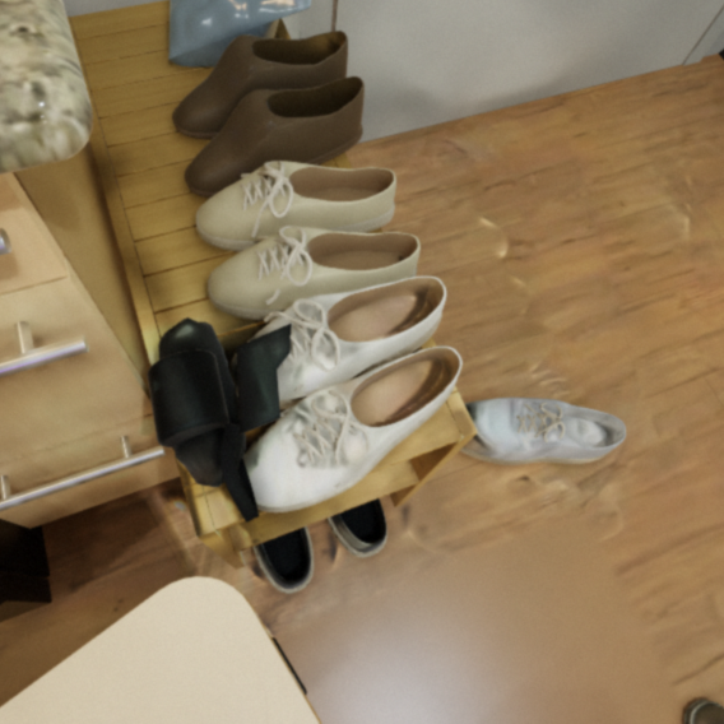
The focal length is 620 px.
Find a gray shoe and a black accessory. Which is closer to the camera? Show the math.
Gray shoe: pixel (546, 435), depth: about 99.3 cm
Black accessory: pixel (214, 458), depth: about 52.4 cm
Comparison: 52.4 < 99.3
Answer: black accessory
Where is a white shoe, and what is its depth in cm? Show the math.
Location: (316, 465)
Opposite edges: (250, 481), (457, 377)
Apparent size = sqrt((457 - 250)^2 + (481 - 377)^2) = 232 px
True size: about 21.2 cm
Distance = focal length * true size / apparent size = 620 * 21.2 / 232 = 56.7 cm
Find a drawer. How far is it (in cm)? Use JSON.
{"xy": [72, 490], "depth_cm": 77.7}
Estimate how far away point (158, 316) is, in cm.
64.3
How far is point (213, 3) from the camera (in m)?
0.731
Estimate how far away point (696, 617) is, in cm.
97.9
